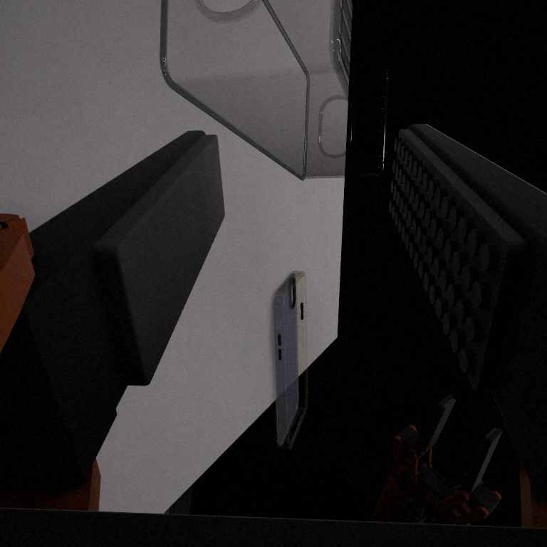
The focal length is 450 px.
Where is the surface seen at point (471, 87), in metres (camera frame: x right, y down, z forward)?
(0.652, -0.613, 1.486)

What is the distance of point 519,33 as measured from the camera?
1.426 metres

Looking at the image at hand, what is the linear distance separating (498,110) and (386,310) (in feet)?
2.459

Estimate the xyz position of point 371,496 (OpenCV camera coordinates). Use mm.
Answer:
(341, 777, 1571)

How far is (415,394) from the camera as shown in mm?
1561

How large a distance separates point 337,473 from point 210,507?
20.61 inches

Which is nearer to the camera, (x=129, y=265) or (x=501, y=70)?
(x=129, y=265)

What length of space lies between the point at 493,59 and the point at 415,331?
0.932m

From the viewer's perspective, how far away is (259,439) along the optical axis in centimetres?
172.3

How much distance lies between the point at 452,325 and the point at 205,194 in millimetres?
54

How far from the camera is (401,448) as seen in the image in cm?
47.1

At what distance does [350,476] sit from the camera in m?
1.596

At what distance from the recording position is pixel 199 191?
0.086 m

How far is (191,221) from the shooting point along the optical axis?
0.080 metres

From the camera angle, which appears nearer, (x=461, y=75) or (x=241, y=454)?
(x=461, y=75)

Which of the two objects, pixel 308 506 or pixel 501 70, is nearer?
pixel 501 70

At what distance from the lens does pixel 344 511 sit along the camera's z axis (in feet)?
5.254
